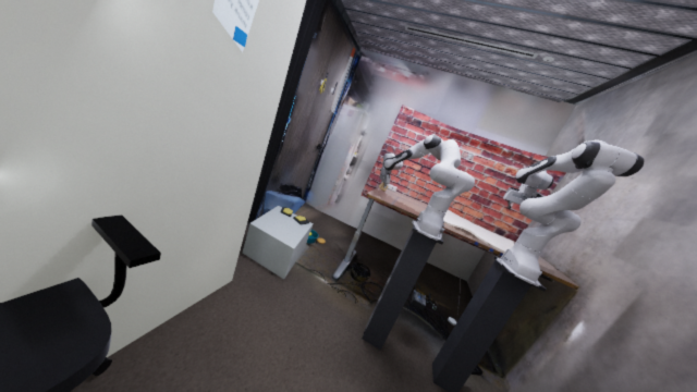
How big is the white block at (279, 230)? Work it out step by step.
Actual size ≈ 59.7 cm
Edge pixels: (259, 263), (292, 211)
Apparent size = √((292 − 259)² + (263 − 211)²) = 62 px
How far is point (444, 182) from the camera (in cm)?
119.0
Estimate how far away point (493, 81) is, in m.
2.532
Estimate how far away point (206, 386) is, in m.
0.950
